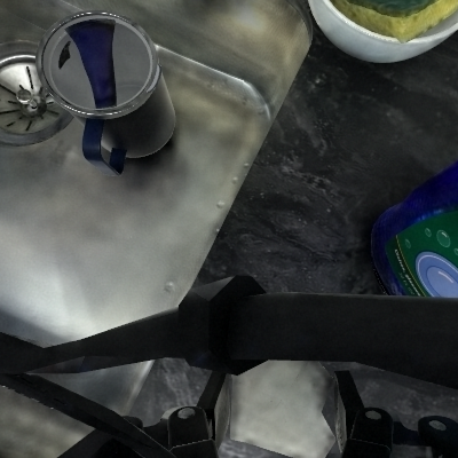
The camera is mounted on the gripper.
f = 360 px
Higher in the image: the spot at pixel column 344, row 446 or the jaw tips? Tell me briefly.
In the image, the jaw tips appear higher than the spot at pixel column 344, row 446.
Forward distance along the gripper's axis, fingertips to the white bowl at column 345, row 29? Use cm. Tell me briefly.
Approximately 5.4 centimetres.
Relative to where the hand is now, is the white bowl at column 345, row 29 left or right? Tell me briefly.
Should be right.
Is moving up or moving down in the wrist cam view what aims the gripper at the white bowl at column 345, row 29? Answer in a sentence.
Go up to aim at the white bowl at column 345, row 29.
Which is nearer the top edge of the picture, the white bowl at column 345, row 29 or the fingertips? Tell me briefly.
The white bowl at column 345, row 29 is closer to the top edge than the fingertips.
